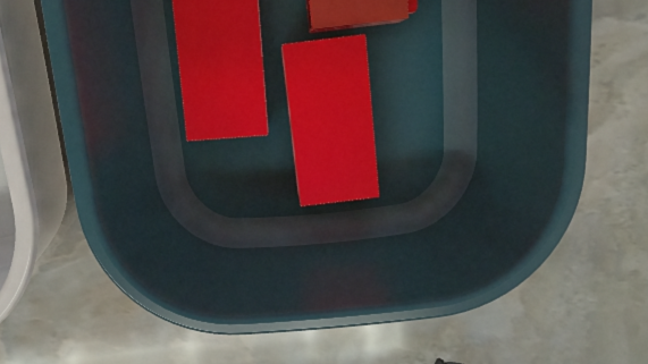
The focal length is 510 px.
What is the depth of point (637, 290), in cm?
24.4
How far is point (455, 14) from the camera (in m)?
0.215
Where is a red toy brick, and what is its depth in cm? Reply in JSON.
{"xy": [232, 49], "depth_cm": 19.5}
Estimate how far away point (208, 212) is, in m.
0.231
